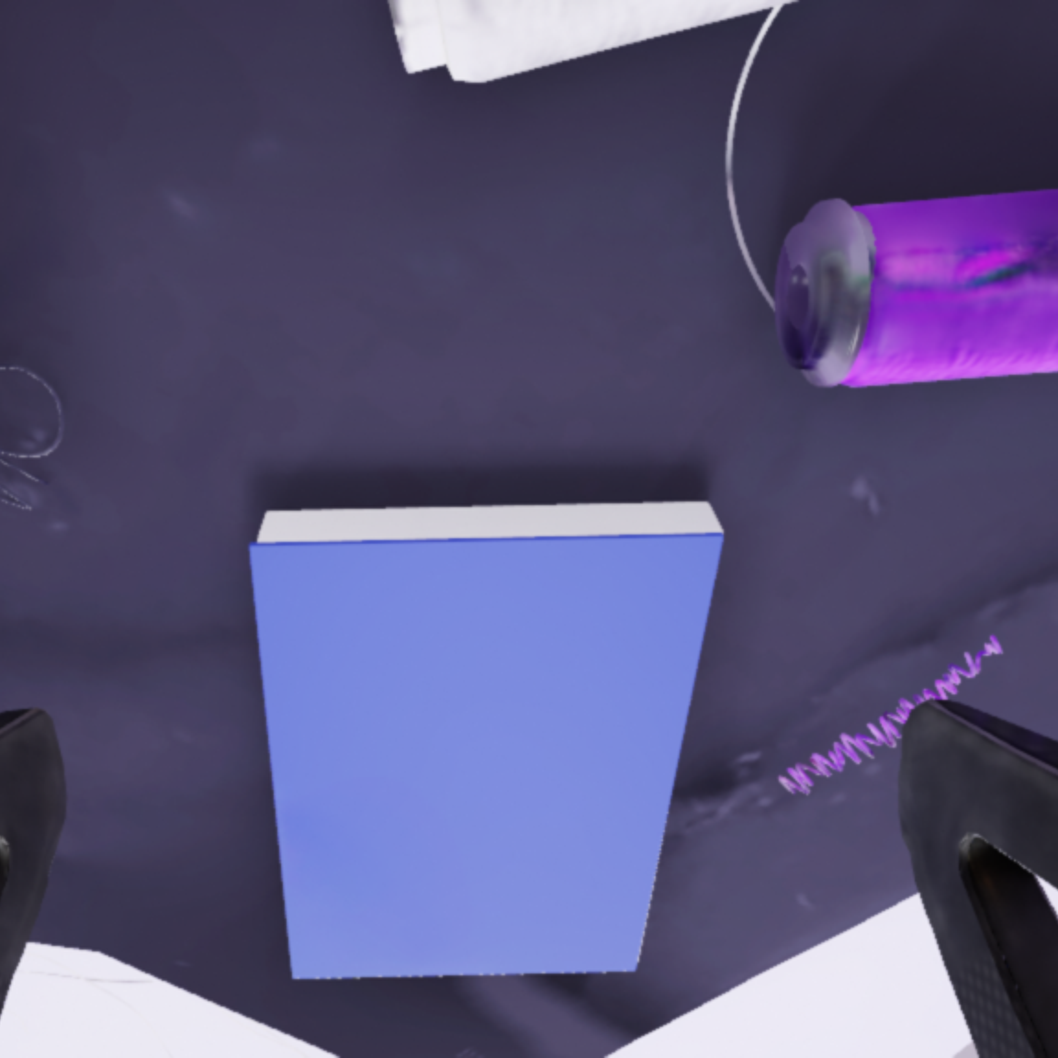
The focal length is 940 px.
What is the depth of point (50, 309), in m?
0.116
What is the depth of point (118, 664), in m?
0.145
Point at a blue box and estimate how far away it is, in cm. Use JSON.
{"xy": [430, 759], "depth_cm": 14.3}
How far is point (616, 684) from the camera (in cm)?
13.6
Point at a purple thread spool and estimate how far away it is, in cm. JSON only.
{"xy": [906, 281], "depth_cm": 9.7}
